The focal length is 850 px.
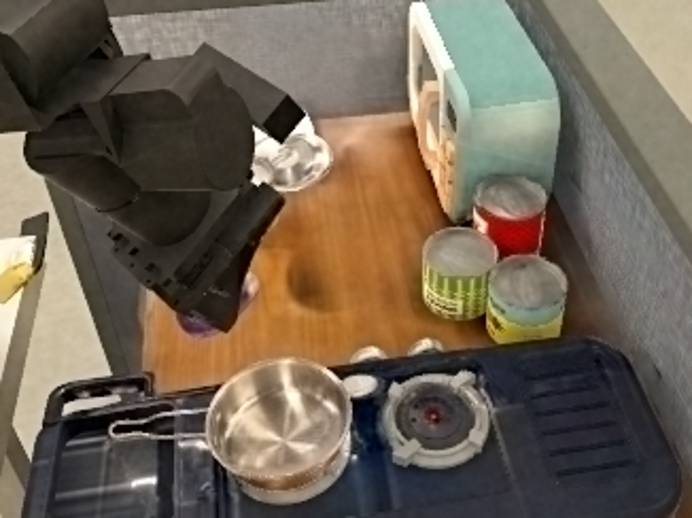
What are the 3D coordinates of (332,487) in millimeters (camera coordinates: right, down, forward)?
(-8, 150, 588)

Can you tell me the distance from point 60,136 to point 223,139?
0.303 ft

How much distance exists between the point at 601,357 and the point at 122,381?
360mm

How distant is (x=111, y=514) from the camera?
612 millimetres

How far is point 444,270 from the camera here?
0.72 metres

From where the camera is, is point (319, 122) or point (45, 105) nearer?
point (45, 105)

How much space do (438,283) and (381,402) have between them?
0.423 ft

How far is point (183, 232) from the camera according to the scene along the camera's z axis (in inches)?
21.43

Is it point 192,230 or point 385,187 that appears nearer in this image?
point 192,230

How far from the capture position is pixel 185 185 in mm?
453

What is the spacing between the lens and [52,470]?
0.60m

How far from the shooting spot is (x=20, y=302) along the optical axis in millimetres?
782

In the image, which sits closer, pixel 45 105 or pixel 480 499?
pixel 45 105

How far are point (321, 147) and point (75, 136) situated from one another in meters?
0.47

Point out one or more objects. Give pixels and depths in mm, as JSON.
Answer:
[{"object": "silver metal saucepan", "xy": [283, 432], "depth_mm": 608}, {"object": "dark blue toy stove", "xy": [398, 514], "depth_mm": 567}]

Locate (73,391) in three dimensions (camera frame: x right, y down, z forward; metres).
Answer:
(-0.200, 0.096, 0.657)

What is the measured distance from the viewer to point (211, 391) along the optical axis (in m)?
0.65

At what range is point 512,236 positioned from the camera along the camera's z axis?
72.8 cm
